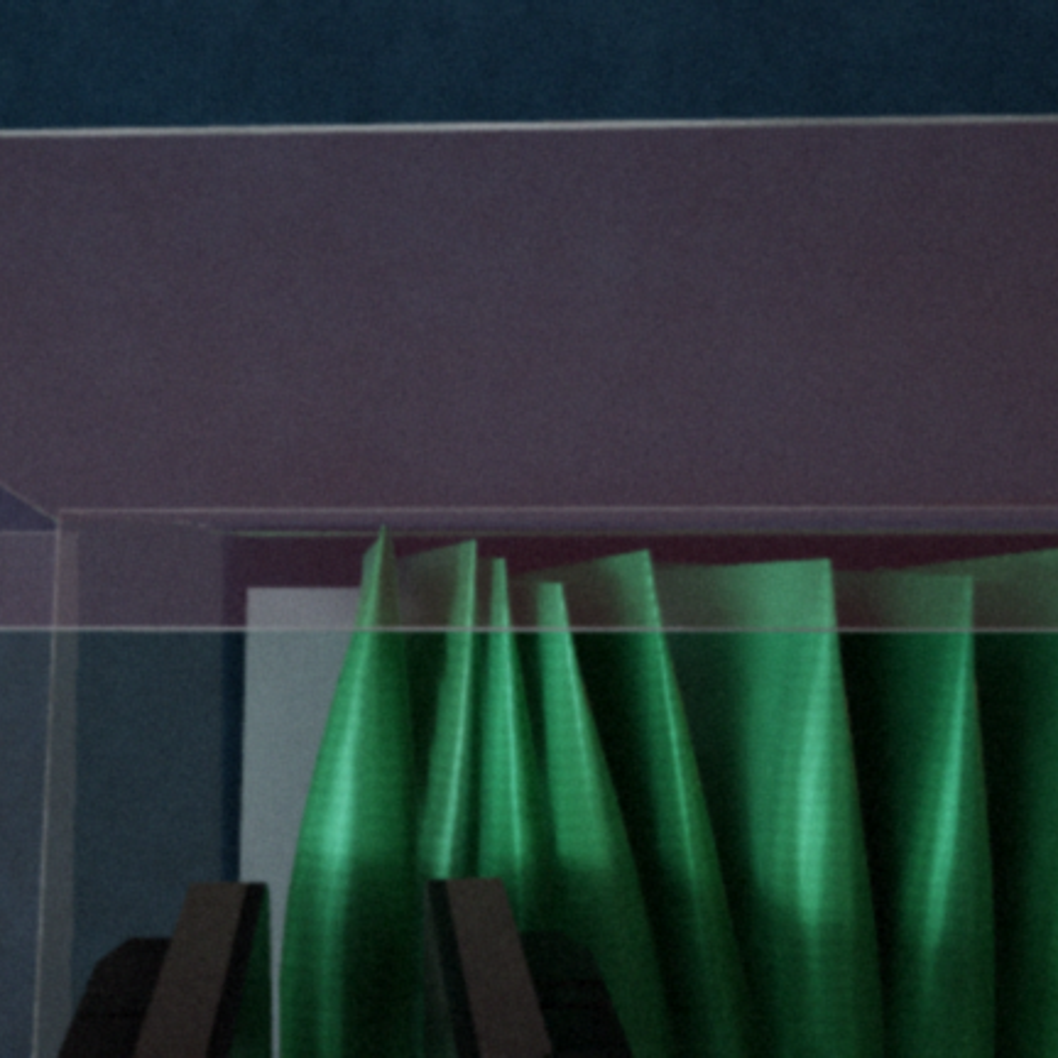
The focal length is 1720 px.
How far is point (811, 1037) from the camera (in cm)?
16.0
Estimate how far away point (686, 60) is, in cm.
25.0
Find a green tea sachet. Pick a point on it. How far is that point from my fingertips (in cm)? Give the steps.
Where the fingertips would meet: pixel (346, 1017), depth ~ 14.9 cm
Green tea sachet: pixel (334, 997), depth ~ 16.0 cm
Forward = object depth - fingertip depth = 16.0 - 14.9 = 1.1 cm
Right of the fingertips ~ -0.2 cm
Down from the fingertips ~ 0.2 cm
Straight-line distance = sqrt(forward**2 + right**2 + down**2) = sqrt(1.1**2 + (-0.2)**2 + 0.2**2) = 1.1 cm
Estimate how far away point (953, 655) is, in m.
0.162
